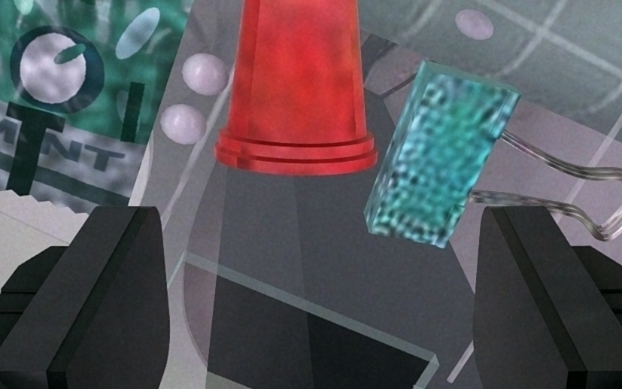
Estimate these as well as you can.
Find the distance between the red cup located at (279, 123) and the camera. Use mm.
Estimated at 144 mm.
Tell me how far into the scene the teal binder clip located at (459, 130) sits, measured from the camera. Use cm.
Its depth is about 16.4 cm.
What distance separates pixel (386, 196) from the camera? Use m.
I'd estimate 0.166 m.
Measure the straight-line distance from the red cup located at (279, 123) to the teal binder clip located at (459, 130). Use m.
Just about 0.040 m.
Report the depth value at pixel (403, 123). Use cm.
Around 16.6 cm.
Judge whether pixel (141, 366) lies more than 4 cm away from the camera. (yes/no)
Yes
